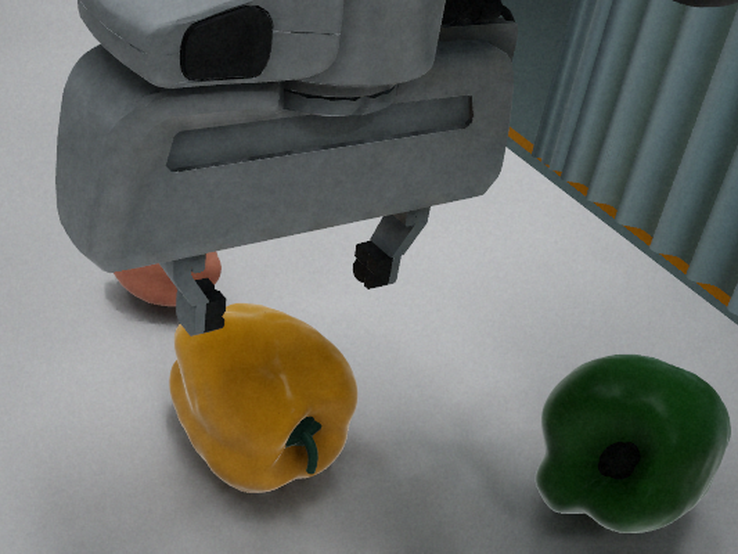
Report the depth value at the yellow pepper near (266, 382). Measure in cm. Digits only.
39.1

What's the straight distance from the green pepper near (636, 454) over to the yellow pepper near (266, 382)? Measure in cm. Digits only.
16.4

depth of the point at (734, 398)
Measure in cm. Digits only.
55.9

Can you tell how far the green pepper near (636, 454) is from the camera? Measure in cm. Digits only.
38.9

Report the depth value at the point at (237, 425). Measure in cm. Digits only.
39.2

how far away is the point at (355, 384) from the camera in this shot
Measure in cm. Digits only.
41.7

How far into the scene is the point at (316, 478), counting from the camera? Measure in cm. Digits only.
44.3

